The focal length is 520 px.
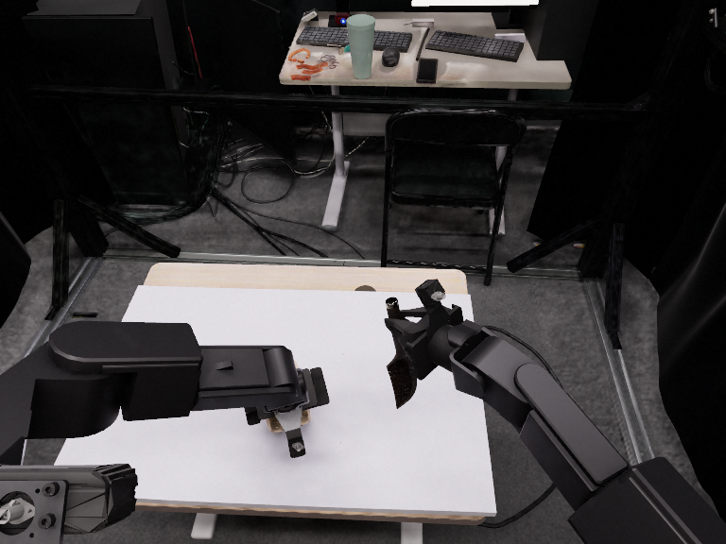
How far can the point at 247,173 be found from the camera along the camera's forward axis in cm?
264.2

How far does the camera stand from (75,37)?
1836 millimetres

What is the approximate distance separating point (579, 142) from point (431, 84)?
22.54 inches

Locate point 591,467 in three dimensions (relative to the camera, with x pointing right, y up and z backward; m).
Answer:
(0.235, -0.201, -0.541)

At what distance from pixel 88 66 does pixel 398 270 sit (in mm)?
1447

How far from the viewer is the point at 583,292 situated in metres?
2.053

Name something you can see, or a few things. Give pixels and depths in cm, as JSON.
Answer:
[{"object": "folding chair", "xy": [462, 169], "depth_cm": 192.7}, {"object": "mint tumbler", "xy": [363, 52], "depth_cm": 169.1}, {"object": "keyboard", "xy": [440, 41], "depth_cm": 191.7}, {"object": "phone", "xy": [428, 71], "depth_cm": 177.6}]

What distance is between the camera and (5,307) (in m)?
1.859

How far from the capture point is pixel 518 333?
1.923 meters

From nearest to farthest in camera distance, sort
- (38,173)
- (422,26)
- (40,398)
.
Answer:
(40,398) < (38,173) < (422,26)

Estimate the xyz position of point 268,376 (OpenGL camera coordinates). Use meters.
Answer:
(-0.134, -0.149, -0.748)

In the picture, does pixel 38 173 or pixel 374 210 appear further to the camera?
pixel 374 210

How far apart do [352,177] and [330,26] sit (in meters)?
0.736

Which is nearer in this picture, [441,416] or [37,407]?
[37,407]

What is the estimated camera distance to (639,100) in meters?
1.576

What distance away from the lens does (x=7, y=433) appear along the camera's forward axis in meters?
0.482

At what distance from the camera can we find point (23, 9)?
1809 mm

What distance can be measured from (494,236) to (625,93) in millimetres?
632
